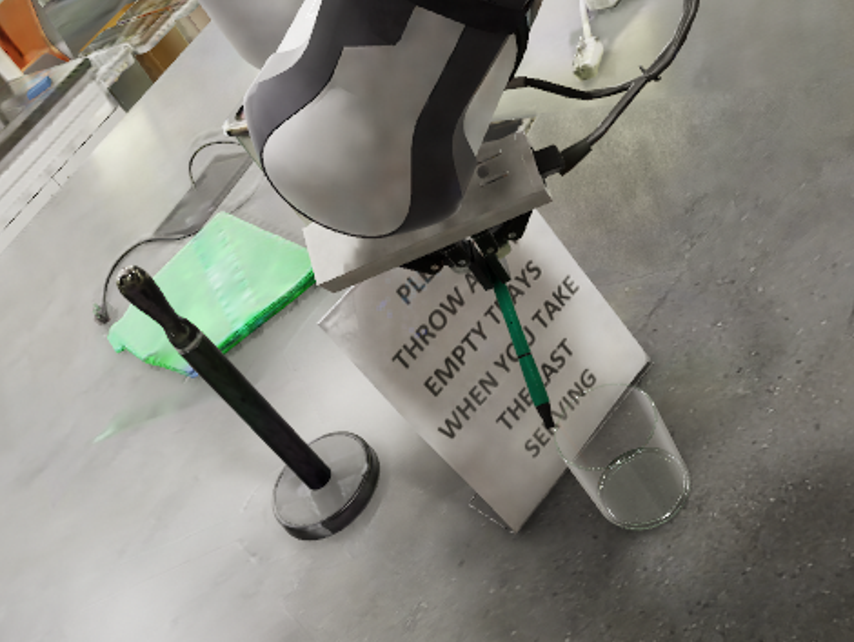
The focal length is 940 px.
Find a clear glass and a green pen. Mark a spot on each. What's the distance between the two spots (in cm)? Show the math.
Clear glass: at (651, 466), depth ≈ 69.4 cm
Green pen: at (515, 333), depth ≈ 66.9 cm
Gap across the image ≈ 14.4 cm
Depth gap = 69.4 - 66.9 = 2.5 cm
Distance = √(gap across the image² + depth gap²) = √(14.4² + 2.5²) = 14.6 cm
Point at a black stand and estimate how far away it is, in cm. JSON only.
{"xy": [333, 484], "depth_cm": 93.1}
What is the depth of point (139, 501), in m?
1.117
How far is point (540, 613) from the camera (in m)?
0.736
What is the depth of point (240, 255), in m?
1.376
